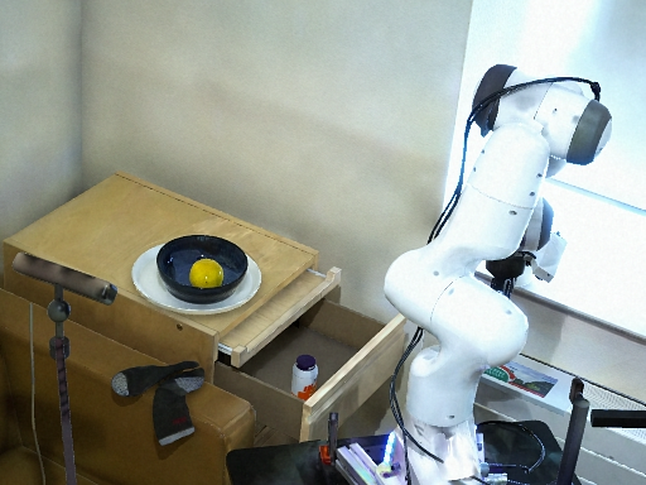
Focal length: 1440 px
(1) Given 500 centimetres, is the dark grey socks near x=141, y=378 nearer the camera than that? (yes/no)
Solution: yes
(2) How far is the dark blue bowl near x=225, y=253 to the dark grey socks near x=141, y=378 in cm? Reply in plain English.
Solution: 38 centimetres
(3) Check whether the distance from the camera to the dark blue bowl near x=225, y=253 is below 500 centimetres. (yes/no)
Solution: yes
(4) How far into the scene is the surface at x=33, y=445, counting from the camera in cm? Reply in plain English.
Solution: The camera is 296 centimetres from the surface at x=33, y=445.
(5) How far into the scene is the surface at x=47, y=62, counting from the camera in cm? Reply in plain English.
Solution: The camera is 327 centimetres from the surface at x=47, y=62.
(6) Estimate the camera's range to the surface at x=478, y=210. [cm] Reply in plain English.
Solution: About 214 centimetres from the camera.
